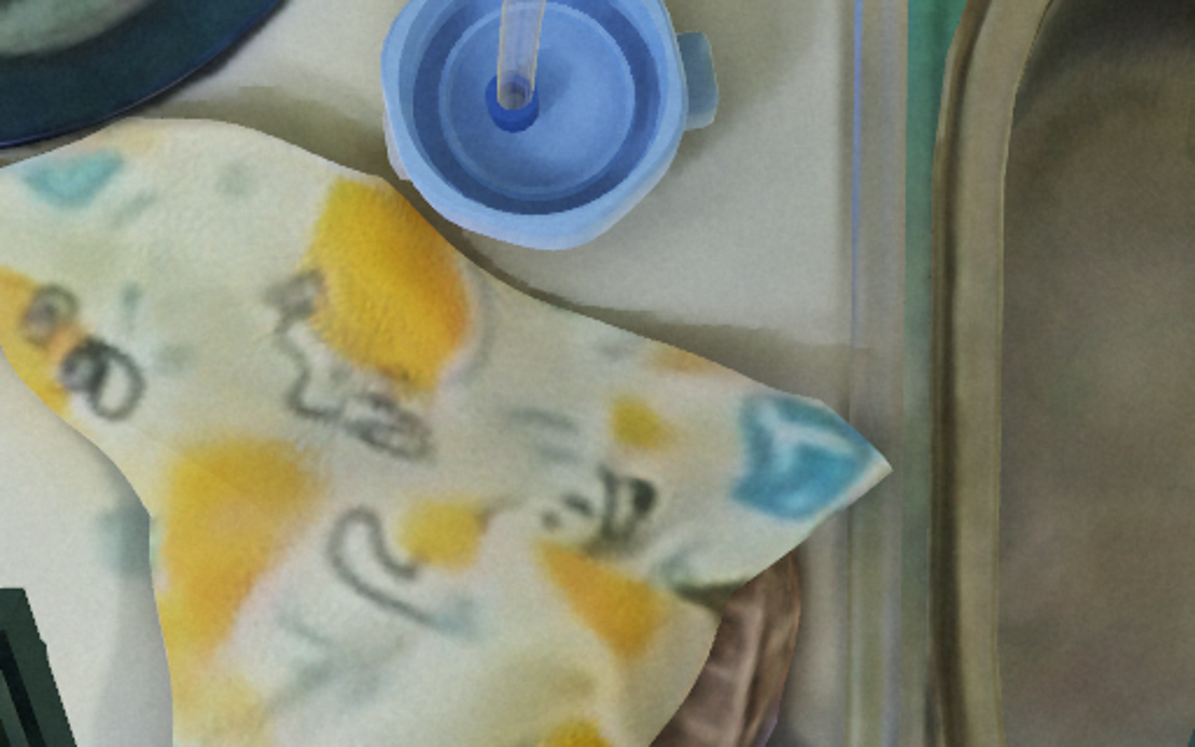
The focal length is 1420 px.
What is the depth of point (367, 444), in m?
0.303
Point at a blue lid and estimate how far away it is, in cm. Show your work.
Location: (540, 103)
Edges: (382, 124), (707, 124)
Apparent size = 707 - 382 = 325 px
Actual size: about 7.0 cm
Depth = focal length * actual size / apparent size = 1420 * 7.0 / 325 = 30.6 cm
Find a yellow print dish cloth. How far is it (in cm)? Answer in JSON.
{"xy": [327, 514], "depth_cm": 29.1}
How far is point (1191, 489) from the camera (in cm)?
48.3
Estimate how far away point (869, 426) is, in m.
0.318
